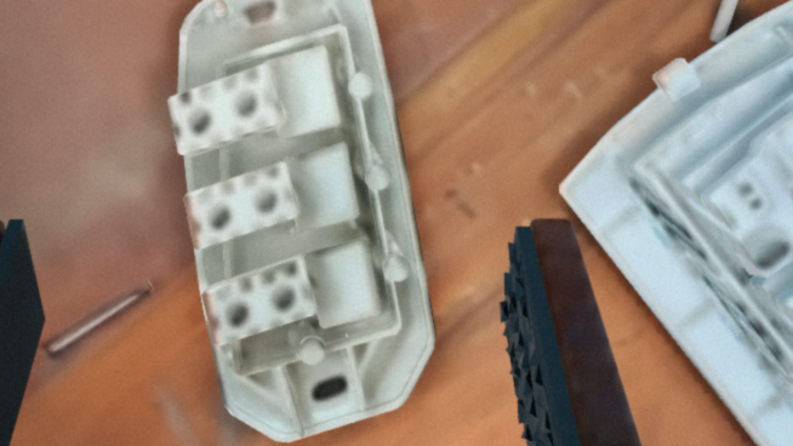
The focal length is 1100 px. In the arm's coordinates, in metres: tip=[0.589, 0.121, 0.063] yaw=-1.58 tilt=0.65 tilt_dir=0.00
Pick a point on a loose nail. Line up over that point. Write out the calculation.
Loose nail: at (112, 309)
Where the gripper would land: (289, 241)
Gap right in the picture ≈ -0.042 m
Gap up in the picture ≈ -0.016 m
Picture right, in the arm's axes = (cos(yaw), sin(yaw)) = (cos(-1.58), sin(-1.58)) = (-0.009, -1.000)
Picture up, in the arm's axes = (-sin(yaw), cos(yaw)) = (1.000, -0.009)
Move = gap right × picture right + gap up × picture up = -0.042 × (-0.009, -1.000) + (-0.016) × (1.000, -0.009) = (-0.016, 0.042) m
Target = tip + move = (0.589, 0.121) + (-0.016, 0.042) = (0.573, 0.163) m
Length of the move = √((-0.016)² + 0.042²) = 0.045 m
Lined up to begin with (within 0.02 m)? 0.045 ≥ 0.02, so no
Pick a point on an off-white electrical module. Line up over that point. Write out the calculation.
Off-white electrical module: at (287, 359)
Where the gripper would land: (289, 241)
Gap right in the picture ≈ -0.001 m
Gap up in the picture ≈ -0.025 m
Picture right, in the arm's axes = (cos(yaw), sin(yaw)) = (cos(-1.58), sin(-1.58)) = (-0.009, -1.000)
Picture up, in the arm's axes = (-sin(yaw), cos(yaw)) = (1.000, -0.009)
Move = gap right × picture right + gap up × picture up = -0.001 × (-0.009, -1.000) + (-0.025) × (1.000, -0.009) = (-0.025, 0.001) m
Target = tip + move = (0.589, 0.121) + (-0.025, 0.001) = (0.564, 0.122) m
Length of the move = √((-0.025)² + 0.001²) = 0.025 m
Lined up to begin with (within 0.02 m)? 0.025 ≥ 0.02, so no
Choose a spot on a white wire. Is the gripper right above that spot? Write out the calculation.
White wire: at (725, 9)
Where the gripper would land: (289, 241)
Gap right in the picture ≈ 0.099 m
Gap up in the picture ≈ 0.053 m
Picture right, in the arm's axes = (cos(yaw), sin(yaw)) = (cos(-1.58), sin(-1.58)) = (-0.009, -1.000)
Picture up, in the arm's axes = (-sin(yaw), cos(yaw)) = (1.000, -0.009)
Move = gap right × picture right + gap up × picture up = 0.099 × (-0.009, -1.000) + 0.053 × (1.000, -0.009) = (0.052, -0.099) m
Target = tip + move = (0.589, 0.121) + (0.052, -0.099) = (0.641, 0.022) m
Length of the move = √(0.052² + (-0.099)²) = 0.112 m
Lined up (within 0.02 m)? 0.112 ≥ 0.02, so no
